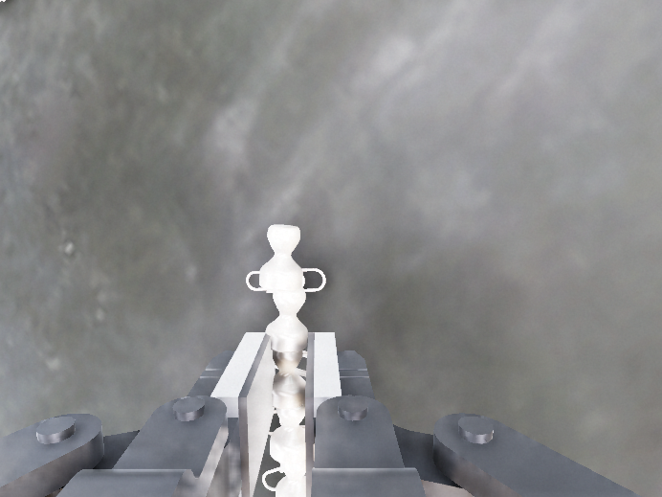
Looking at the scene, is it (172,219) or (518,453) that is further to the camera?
(172,219)

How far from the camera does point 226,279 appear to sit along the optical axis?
145 millimetres

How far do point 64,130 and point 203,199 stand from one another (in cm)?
5.7

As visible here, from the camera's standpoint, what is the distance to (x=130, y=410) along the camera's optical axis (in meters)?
0.160

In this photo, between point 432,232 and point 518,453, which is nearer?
point 518,453

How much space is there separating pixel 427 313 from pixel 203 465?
0.088 m

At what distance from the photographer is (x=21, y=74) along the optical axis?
0.151 meters

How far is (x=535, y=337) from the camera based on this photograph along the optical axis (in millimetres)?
127

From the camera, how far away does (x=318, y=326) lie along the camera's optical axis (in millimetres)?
140

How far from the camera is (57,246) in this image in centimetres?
15.7

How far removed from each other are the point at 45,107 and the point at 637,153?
0.602 feet

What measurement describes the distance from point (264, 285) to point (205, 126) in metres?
0.062

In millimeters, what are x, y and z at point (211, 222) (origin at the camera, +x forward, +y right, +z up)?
(143, -39, 8)

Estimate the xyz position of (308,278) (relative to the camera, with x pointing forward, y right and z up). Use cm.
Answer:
(13.9, -0.7, -0.9)

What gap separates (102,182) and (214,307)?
58 mm

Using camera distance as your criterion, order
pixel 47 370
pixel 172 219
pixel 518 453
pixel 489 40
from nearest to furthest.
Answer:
pixel 518 453, pixel 489 40, pixel 172 219, pixel 47 370

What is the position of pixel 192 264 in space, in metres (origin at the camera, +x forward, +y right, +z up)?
(0.147, -0.047, -0.005)

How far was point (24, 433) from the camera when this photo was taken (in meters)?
0.065

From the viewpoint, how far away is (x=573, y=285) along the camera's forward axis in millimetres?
123

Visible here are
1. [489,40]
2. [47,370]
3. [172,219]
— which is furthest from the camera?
[47,370]

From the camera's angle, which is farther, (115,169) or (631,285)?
(115,169)

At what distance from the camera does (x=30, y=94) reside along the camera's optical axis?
151 mm

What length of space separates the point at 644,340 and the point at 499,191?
5.6 cm
